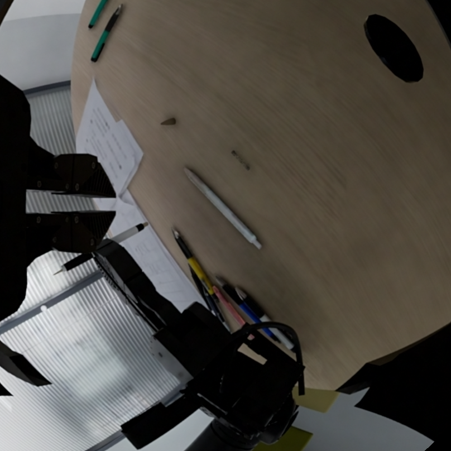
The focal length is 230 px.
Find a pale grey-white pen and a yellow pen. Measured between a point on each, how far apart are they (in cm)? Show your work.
Pale grey-white pen: pixel (208, 191), depth ≈ 28.0 cm
Yellow pen: pixel (198, 273), depth ≈ 36.0 cm
Difference in the image plane ≈ 12.7 cm
Depth difference = 36.0 − 28.0 = 8.0 cm
Distance = √(difference in the image plane² + depth difference²) = √(12.7² + 8.0²) = 15.0 cm
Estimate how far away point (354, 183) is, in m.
0.163
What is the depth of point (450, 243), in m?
0.108
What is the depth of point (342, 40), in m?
0.124
